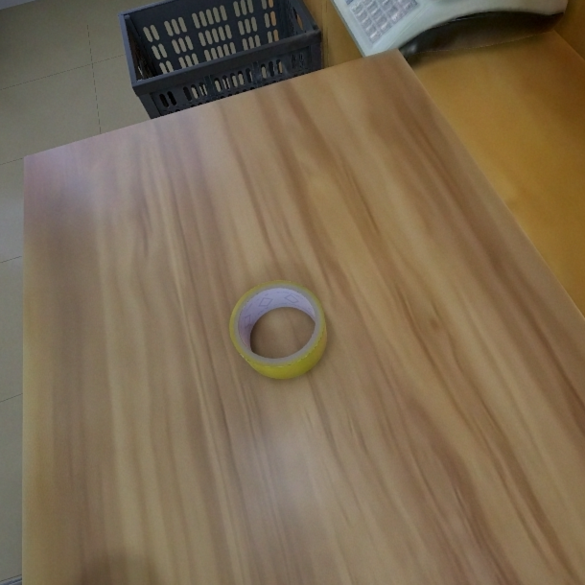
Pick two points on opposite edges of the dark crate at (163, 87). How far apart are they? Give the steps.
True size ≈ 49.1 cm
Opposite edges: (128, 68), (311, 15)
Size in pixels = √((311 − 128)² + (68 − 15)²) = 191 px
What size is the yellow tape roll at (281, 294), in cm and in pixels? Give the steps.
True size ≈ 10.1 cm
Opposite edges: (246, 293), (315, 363)
Size in pixels = √((315 − 246)² + (363 − 293)²) = 98 px
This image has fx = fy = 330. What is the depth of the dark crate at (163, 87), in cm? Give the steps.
Distance from the camera = focal length × true size / size in pixels = 330 × 49.1 / 191 = 84.8 cm
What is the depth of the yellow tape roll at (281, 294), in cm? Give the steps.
Distance from the camera = focal length × true size / size in pixels = 330 × 10.1 / 98 = 34.0 cm
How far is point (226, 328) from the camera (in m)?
0.378
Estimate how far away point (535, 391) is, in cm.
32.9
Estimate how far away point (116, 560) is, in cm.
30.3
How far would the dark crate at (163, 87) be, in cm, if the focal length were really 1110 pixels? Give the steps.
Distance from the camera = focal length × true size / size in pixels = 1110 × 49.1 / 191 = 285.3 cm
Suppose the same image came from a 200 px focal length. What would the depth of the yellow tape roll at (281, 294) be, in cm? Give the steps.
Distance from the camera = focal length × true size / size in pixels = 200 × 10.1 / 98 = 20.6 cm
